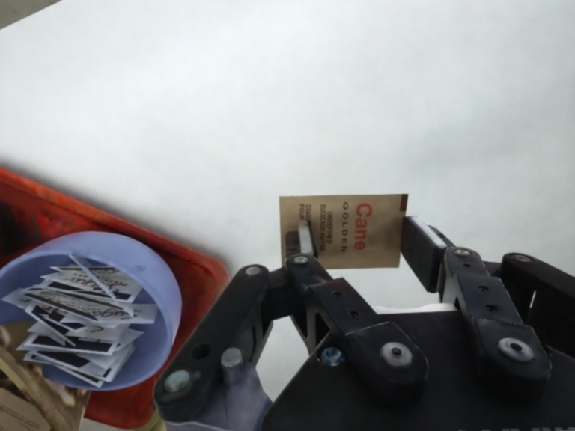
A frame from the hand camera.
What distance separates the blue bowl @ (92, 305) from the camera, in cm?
Approximately 26.3 cm.

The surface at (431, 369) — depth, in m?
Approximately 0.075 m.

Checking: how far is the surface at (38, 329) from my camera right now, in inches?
Approximately 9.6 in.

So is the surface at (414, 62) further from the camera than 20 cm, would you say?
Yes.

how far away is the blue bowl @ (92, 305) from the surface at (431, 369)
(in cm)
Approximately 27.4 cm.

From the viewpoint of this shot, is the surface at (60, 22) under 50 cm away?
Yes.

